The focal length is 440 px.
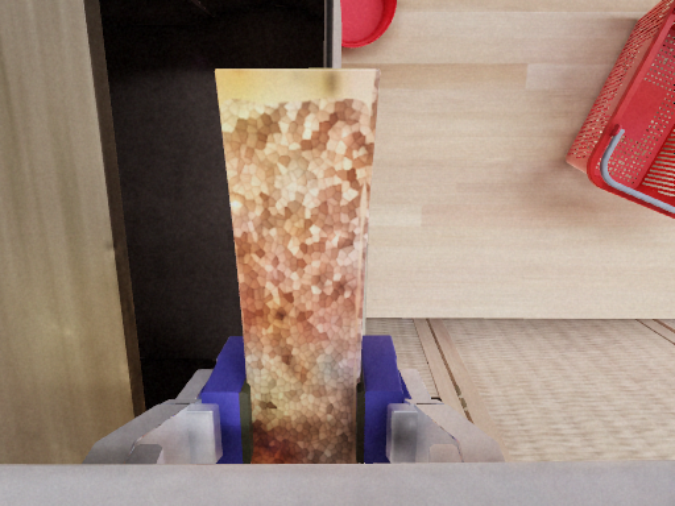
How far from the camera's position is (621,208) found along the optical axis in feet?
2.300

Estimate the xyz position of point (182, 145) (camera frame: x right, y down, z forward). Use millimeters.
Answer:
(-150, -104, 429)

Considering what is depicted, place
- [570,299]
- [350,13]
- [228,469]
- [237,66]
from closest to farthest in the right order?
[228,469] < [237,66] < [350,13] < [570,299]

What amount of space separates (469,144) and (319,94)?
0.633m

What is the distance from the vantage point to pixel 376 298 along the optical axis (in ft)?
2.439

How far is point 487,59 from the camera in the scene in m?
0.645

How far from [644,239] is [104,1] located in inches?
31.03

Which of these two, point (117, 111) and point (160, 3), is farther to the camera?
point (117, 111)

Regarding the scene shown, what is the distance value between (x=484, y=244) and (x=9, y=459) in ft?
2.107

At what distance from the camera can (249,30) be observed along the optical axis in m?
0.403

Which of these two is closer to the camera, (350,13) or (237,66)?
(237,66)

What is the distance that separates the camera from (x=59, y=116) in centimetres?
21.3

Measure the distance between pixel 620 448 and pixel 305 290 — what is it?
561mm

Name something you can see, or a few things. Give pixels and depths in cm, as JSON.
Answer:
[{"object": "red basket", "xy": [632, 88], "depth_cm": 52.0}]

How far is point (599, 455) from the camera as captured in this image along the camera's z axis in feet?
1.626

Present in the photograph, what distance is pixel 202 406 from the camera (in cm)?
10.2

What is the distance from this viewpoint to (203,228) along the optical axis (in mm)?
449

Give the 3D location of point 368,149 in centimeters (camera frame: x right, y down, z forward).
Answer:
(0.7, -2.2, 9.5)
